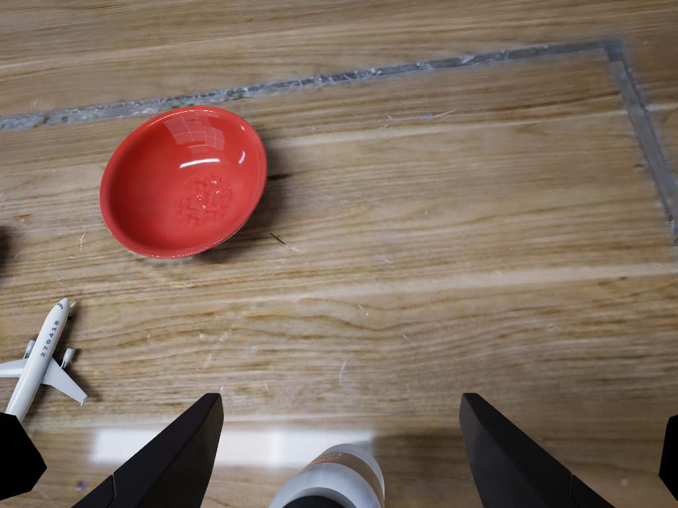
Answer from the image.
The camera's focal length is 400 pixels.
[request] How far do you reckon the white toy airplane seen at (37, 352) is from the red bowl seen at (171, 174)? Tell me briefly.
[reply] Around 211 mm, point to point.
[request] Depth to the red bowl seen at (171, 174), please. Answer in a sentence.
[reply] It's roughly 431 mm from the lens.
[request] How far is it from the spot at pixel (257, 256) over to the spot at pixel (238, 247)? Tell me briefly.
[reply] Estimated: 23 mm.
